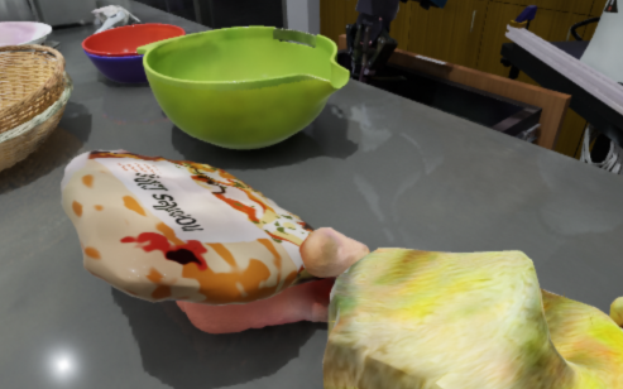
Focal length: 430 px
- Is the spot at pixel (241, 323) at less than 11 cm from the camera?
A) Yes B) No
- B)
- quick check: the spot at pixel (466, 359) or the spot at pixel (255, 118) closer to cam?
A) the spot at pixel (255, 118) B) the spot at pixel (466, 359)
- B)
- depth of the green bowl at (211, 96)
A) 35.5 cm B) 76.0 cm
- A)
